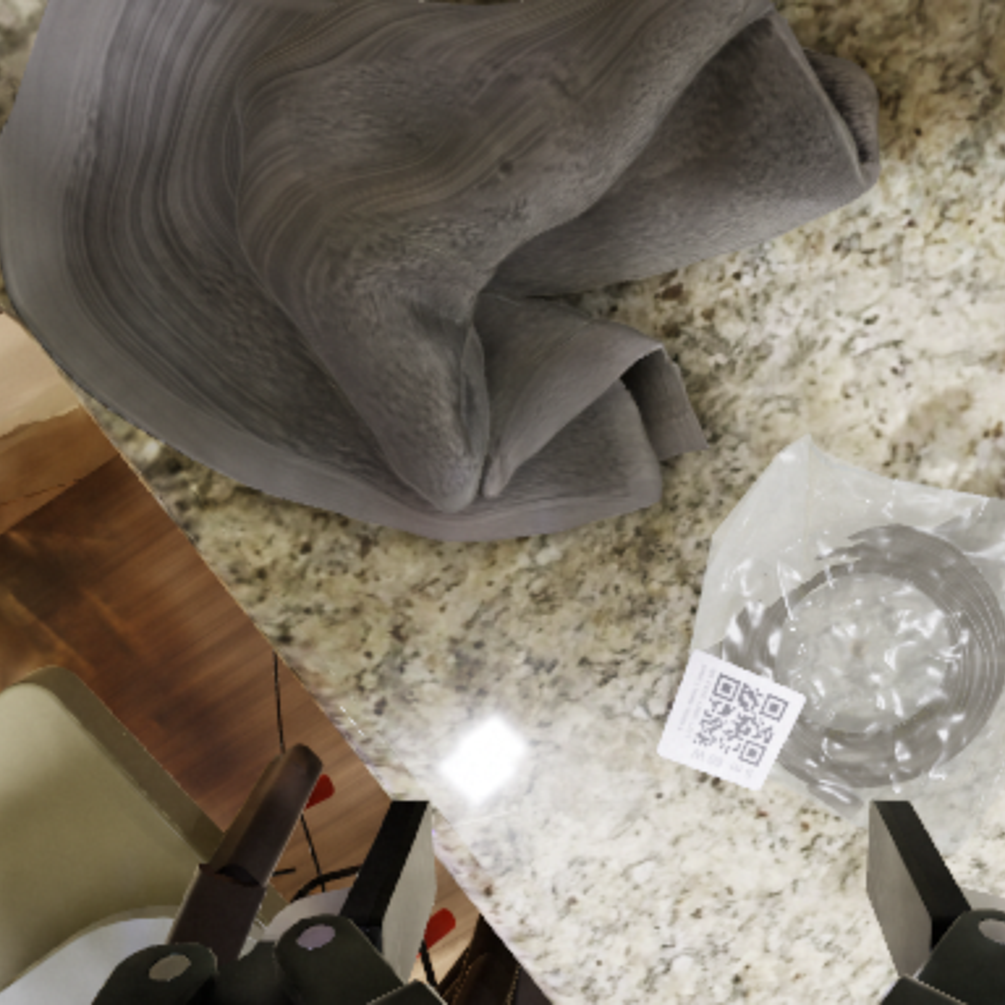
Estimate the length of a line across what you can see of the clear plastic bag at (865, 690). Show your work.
Real size ≈ 15.6 cm
Edge pixels: (828, 810), (930, 487)
Size in pixels = √((930 - 828)² + (810 - 487)²) = 339 px
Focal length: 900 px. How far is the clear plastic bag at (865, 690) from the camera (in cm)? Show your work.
Depth = focal length · real size / size in pixels = 900 · 15.6 / 339 = 41.4 cm
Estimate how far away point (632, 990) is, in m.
0.455
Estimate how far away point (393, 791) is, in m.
0.432
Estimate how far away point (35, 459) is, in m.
0.889
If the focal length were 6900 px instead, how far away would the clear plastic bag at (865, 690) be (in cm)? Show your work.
Depth = focal length · real size / size in pixels = 6900 · 15.6 / 339 = 317.5 cm
